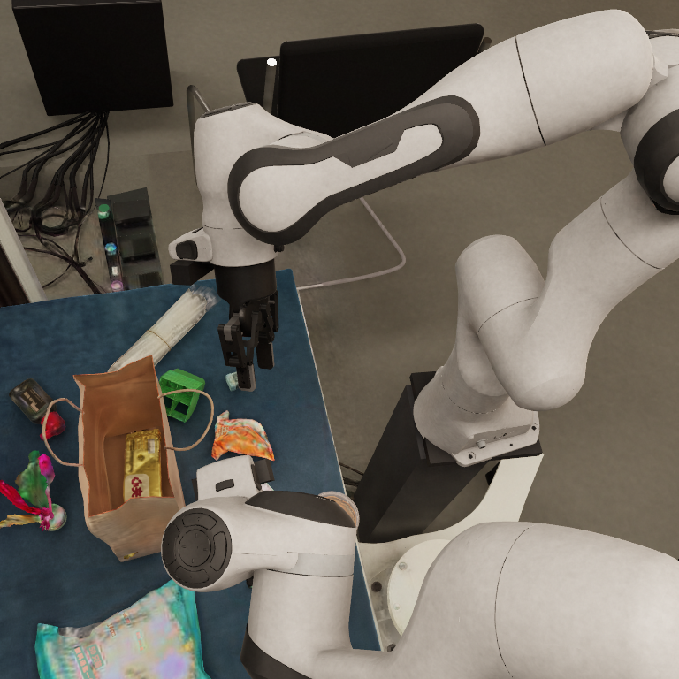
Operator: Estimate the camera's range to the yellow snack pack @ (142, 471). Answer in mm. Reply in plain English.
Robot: The z-distance from the camera to the yellow snack pack @ (142, 471) is 1080 mm.
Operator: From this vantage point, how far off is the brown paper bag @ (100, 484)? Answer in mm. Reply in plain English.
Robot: Seen from the camera, the brown paper bag @ (100, 484) lies at a depth of 1007 mm.
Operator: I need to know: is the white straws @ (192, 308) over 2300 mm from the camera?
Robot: no
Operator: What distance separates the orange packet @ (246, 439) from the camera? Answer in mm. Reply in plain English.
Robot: Along the camera's viewing axis, the orange packet @ (246, 439) is 1129 mm out.
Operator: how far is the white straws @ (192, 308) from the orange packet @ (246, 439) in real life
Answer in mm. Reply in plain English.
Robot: The vector from the orange packet @ (246, 439) to the white straws @ (192, 308) has a length of 267 mm.
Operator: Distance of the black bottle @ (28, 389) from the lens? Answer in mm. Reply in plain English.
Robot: The distance from the camera to the black bottle @ (28, 389) is 1132 mm.
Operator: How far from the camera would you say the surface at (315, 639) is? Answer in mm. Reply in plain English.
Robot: Measured from the camera, the surface at (315, 639) is 622 mm away.
